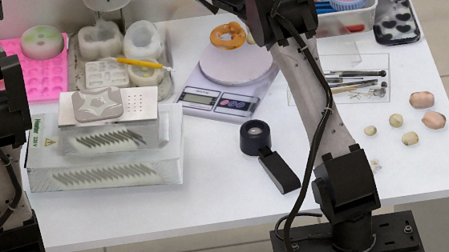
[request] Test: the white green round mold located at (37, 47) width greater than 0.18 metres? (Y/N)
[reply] N
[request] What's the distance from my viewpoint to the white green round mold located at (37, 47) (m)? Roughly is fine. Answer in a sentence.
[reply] From where the picture was taken, the white green round mold located at (37, 47) is about 3.0 metres away.
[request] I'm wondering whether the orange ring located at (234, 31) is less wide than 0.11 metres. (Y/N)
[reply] Y
